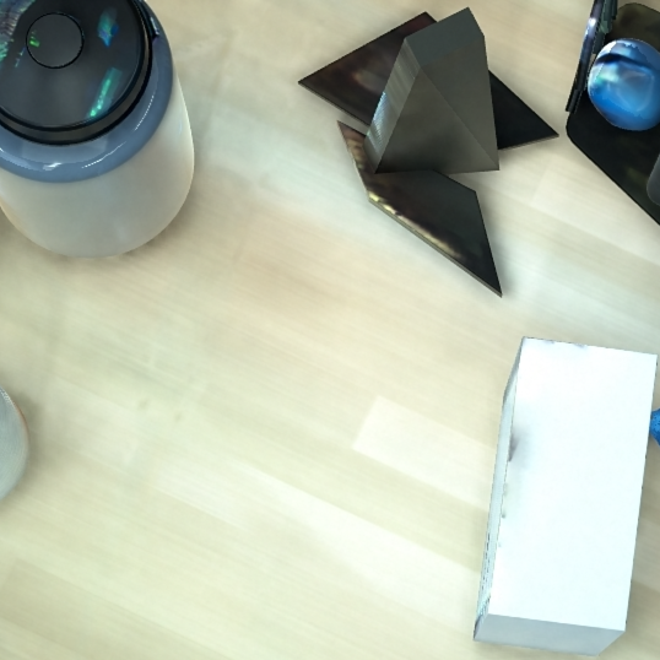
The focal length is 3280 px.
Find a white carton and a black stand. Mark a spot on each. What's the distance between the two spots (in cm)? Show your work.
White carton: pixel (601, 395), depth ≈ 131.5 cm
Black stand: pixel (442, 101), depth ≈ 136.8 cm
Offset across the image ≈ 13.8 cm
Depth offset = 136.8 - 131.5 = 5.3 cm
Distance = √(offset across the image² + depth offset²) = √(13.8² + 5.3²) = 14.8 cm
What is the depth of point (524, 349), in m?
1.317
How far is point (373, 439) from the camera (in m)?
1.471
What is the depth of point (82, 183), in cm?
131.5
